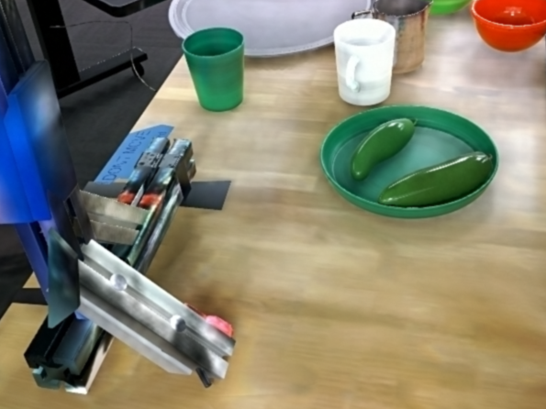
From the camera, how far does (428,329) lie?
24.60 inches

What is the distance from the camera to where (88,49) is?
2728 millimetres

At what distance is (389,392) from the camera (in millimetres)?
579

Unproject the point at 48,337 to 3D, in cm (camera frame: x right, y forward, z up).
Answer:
(-18.1, 59.3, -10.7)

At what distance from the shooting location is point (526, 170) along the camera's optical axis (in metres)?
0.780

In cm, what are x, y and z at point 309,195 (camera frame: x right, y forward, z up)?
(3.9, 77.5, 0.9)

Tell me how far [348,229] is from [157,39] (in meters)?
2.177

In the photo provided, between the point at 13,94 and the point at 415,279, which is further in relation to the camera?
the point at 415,279

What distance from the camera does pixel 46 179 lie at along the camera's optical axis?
0.515 meters

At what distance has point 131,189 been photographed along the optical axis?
73.5 centimetres

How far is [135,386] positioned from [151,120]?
401 mm

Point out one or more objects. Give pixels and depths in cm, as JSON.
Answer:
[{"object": "white mug", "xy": [372, 54], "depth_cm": 84.9}, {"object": "green vegetable", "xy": [369, 152], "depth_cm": 78.1}, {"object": "green cup", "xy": [219, 64], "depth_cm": 86.2}, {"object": "orange bowl", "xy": [510, 24], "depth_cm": 100.6}]

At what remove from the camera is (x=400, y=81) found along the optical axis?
93.8 cm

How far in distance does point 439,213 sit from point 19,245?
4.749ft

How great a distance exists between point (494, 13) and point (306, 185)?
16.52 inches

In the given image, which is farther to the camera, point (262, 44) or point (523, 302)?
point (262, 44)

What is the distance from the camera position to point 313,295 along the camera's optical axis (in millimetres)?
665

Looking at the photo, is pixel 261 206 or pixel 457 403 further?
pixel 261 206
